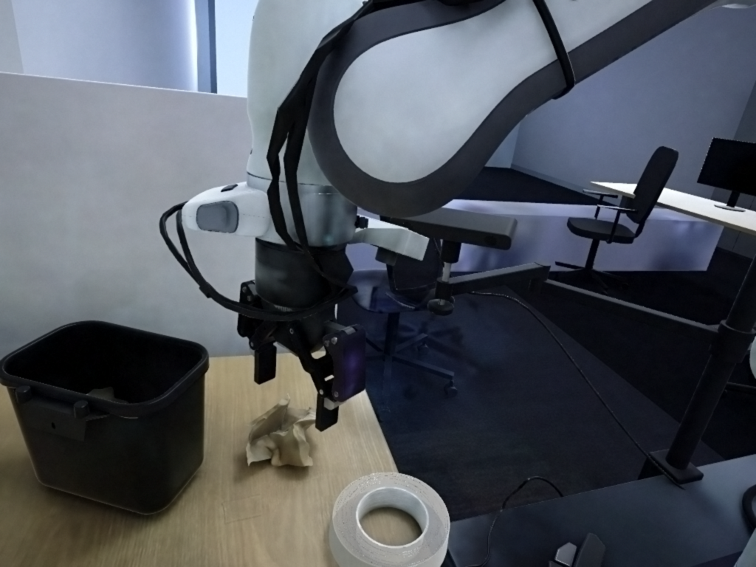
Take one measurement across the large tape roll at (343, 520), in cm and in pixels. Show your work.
Physical size ~ 13.1 cm
Edge pixels: (331, 519), (449, 519)
Size in the image = 449 - 331 = 118 px
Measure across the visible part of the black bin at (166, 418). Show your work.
Physical size ~ 19.1 cm
Edge pixels: (82, 496), (121, 324)
Size in the image = sqrt((121 - 82)**2 + (496 - 324)**2) = 176 px
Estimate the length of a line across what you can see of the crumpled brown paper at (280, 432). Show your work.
Physical size ~ 8.0 cm
Edge pixels: (280, 401), (280, 465)
Size in the image = 465 - 401 = 64 px
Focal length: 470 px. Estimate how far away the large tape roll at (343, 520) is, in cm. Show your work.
Depth = focal length * physical size / size in the image = 470 * 13.1 / 118 = 52.2 cm
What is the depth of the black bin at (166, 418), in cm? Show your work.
Depth = focal length * physical size / size in the image = 470 * 19.1 / 176 = 51.0 cm
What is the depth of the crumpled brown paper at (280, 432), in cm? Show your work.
Depth = focal length * physical size / size in the image = 470 * 8.0 / 64 = 58.8 cm
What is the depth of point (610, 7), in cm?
20.2
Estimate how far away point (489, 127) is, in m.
0.22
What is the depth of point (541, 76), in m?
0.21
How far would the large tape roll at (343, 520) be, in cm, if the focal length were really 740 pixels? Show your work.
Depth = focal length * physical size / size in the image = 740 * 13.1 / 118 = 82.2 cm
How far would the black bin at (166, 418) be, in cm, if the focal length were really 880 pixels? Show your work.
Depth = focal length * physical size / size in the image = 880 * 19.1 / 176 = 95.5 cm
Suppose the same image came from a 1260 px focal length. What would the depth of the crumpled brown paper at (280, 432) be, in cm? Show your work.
Depth = focal length * physical size / size in the image = 1260 * 8.0 / 64 = 157.5 cm
